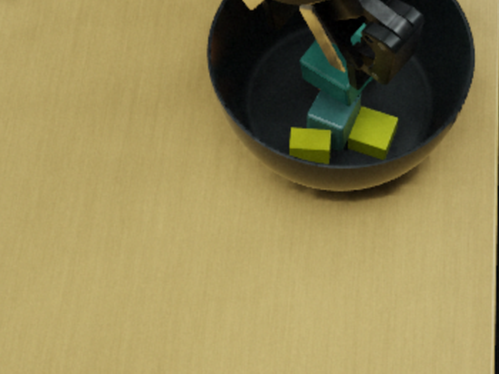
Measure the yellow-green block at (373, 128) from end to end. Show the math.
True size ≈ 3.0 cm
Endpoints: (365, 154), (379, 111)
Size in the image = √((379 − 365)² + (154 − 111)²) = 45 px
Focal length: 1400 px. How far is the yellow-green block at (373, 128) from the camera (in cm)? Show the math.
Depth = focal length × true size / size in the image = 1400 × 3.0 / 45 = 93.3 cm
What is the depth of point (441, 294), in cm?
88.1
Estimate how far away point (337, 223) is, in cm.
90.3
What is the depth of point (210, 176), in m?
0.917
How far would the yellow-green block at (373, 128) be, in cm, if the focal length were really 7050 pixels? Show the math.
Depth = focal length × true size / size in the image = 7050 × 3.0 / 45 = 470.0 cm
